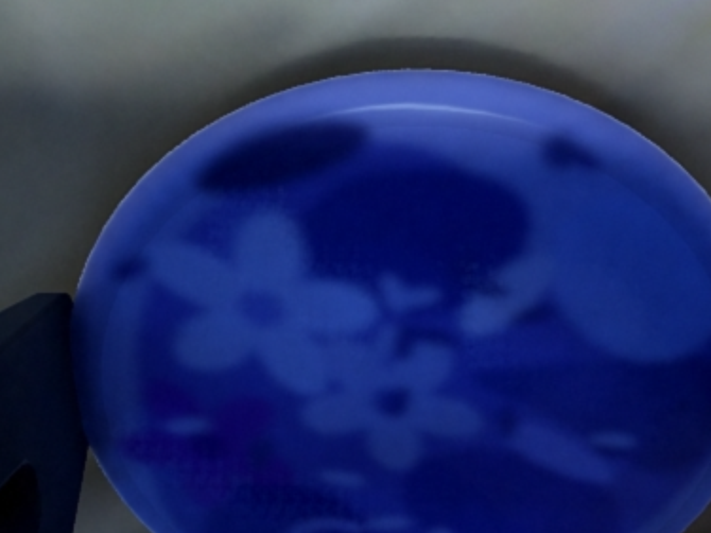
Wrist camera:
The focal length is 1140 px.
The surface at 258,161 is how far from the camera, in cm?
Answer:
Its depth is about 8.3 cm.
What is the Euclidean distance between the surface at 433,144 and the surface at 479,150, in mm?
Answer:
approx 3 mm
